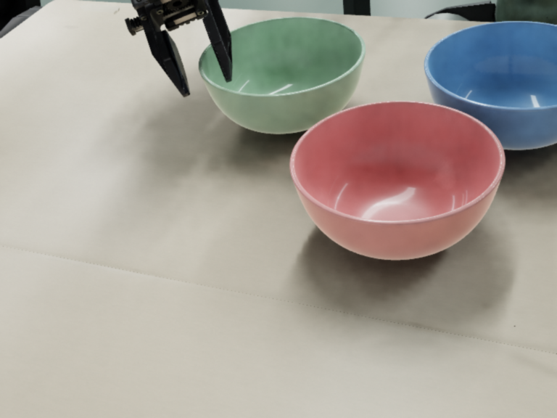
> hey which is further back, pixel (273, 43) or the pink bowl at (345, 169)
pixel (273, 43)
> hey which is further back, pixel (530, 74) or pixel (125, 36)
pixel (125, 36)
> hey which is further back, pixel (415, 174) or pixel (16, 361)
pixel (415, 174)
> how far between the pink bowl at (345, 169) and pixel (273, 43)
179 mm
